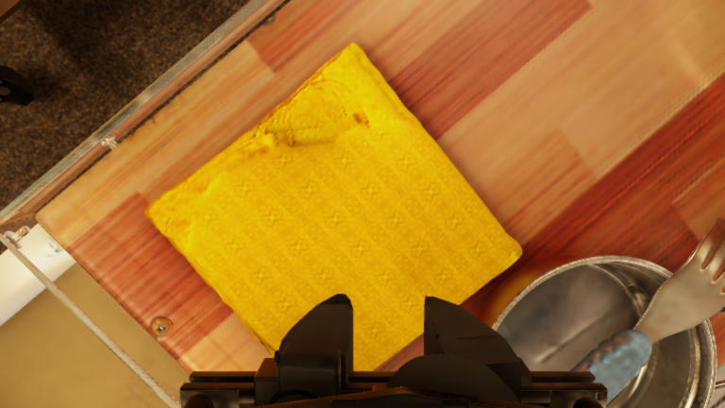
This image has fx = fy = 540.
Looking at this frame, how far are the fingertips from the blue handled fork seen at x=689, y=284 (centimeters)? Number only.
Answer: 11.5
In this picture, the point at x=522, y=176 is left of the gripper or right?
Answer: right
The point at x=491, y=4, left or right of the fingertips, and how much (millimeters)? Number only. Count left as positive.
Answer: -42
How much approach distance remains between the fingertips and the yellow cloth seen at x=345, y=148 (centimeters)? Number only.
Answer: 4.1
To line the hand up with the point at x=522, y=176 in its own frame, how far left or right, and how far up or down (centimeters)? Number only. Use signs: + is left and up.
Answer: (-5.8, +4.7)
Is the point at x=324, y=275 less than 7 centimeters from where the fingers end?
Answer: Yes
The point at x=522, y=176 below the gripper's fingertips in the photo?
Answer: No
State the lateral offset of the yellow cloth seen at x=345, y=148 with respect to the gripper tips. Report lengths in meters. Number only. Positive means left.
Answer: +0.015
